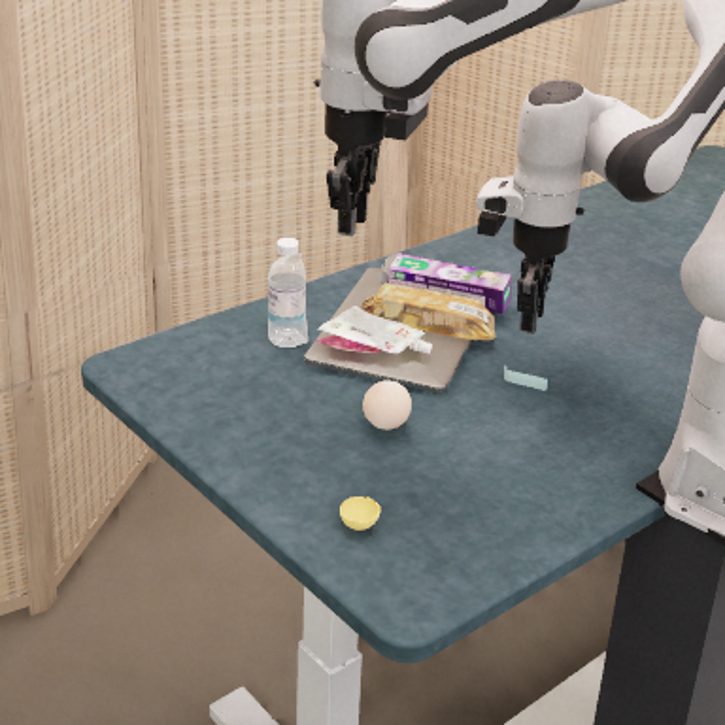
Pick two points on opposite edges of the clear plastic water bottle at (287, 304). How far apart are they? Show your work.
True span ≈ 13.7 cm
Edge pixels: (287, 256), (287, 346)
Span in the image = 346 - 256 = 90 px
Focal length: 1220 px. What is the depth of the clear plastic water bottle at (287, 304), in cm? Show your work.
Depth = focal length * true span / span in the image = 1220 * 13.7 / 90 = 185.7 cm
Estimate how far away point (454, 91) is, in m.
3.044
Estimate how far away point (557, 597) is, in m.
2.418
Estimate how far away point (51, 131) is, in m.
2.006
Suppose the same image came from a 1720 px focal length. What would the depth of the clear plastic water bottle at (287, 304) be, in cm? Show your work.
Depth = focal length * true span / span in the image = 1720 * 13.7 / 90 = 261.8 cm
